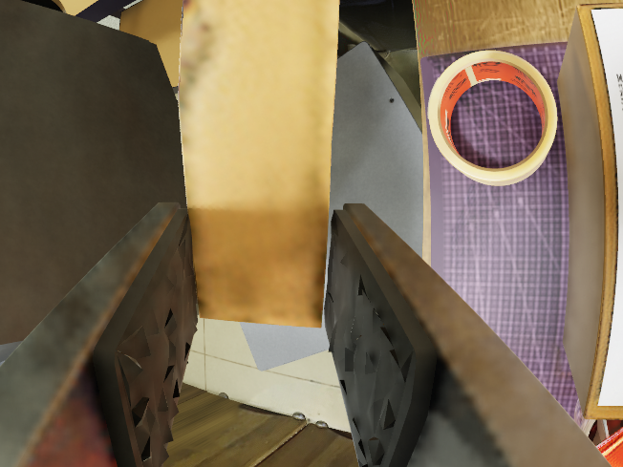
Prompt: Horizontal alignment with the tape roll seen at x=464, y=75 requires moving which way, left or right?
Response: right

Prompt: fingertips to the tape roll seen at x=464, y=75, forward component along the gripper's pointing direction only?
Response: 22.3 centimetres

Prompt: Please estimate how far the small cardboard parcel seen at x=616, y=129 lies ahead of the gripper tips along its pointing axis.
Response: 7.6 centimetres

Prompt: need to line the fingers up with the small cardboard parcel, which way, left or right?
Response: right

Prompt: wrist cam: the small cardboard parcel above or below the jaws' center line, how far
Response: up by 3.0 centimetres

